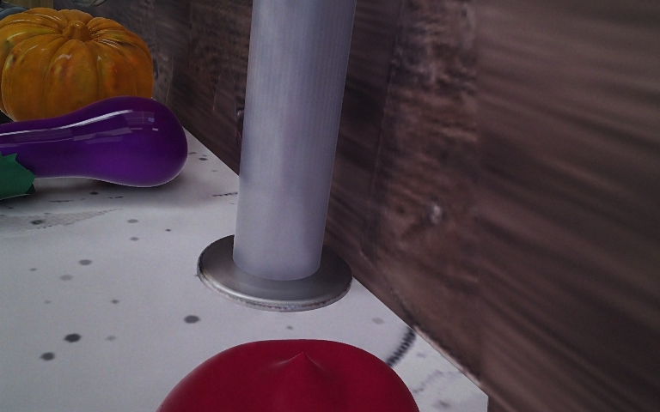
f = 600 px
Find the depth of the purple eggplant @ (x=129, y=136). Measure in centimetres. 19.9cm
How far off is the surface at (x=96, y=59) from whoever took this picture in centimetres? 22.6cm
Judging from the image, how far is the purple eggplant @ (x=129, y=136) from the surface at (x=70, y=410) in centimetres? 10.6cm
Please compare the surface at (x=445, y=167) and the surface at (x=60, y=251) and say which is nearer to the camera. the surface at (x=445, y=167)
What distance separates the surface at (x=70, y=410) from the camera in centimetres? 11.5cm
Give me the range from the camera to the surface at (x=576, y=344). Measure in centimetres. 11.5cm
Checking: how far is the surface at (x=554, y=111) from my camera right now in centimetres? 11.5cm
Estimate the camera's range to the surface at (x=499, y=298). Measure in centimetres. 13.1cm
